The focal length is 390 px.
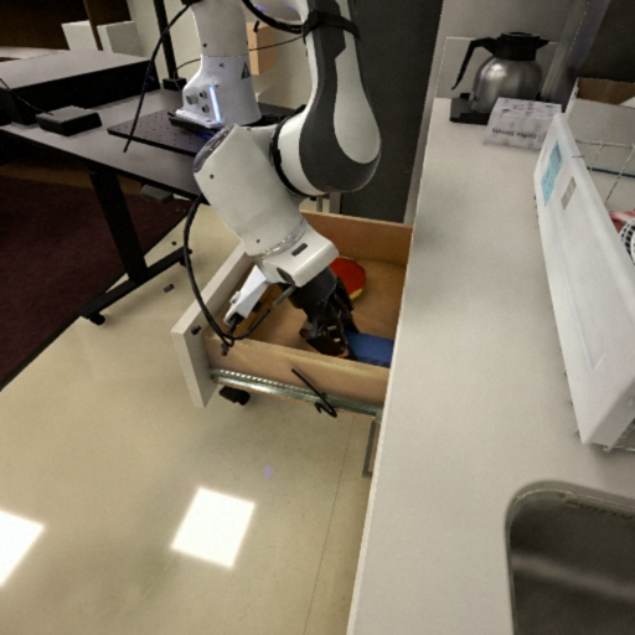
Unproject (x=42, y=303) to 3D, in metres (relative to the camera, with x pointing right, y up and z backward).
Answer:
(-1.247, 0.065, -1.763)

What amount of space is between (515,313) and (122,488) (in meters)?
1.188

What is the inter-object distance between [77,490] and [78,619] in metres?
0.337

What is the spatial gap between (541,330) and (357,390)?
0.228 m

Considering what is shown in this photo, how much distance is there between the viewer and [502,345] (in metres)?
0.419

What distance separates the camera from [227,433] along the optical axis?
1.295 metres

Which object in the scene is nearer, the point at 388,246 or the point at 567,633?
the point at 567,633

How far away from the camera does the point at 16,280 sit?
1882mm

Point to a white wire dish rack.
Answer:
(592, 287)

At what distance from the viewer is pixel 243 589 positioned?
0.972 meters

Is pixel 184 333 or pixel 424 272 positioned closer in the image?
pixel 184 333

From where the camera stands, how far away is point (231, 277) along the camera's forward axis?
1.927ft

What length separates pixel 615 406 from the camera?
25.9 cm

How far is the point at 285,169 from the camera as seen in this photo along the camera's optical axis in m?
0.461

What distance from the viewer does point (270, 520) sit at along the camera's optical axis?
1.095 metres

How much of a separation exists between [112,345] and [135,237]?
46.9 cm

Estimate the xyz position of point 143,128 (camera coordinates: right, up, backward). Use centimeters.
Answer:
(-46.2, 50.2, -103.0)

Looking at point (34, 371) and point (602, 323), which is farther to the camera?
point (34, 371)
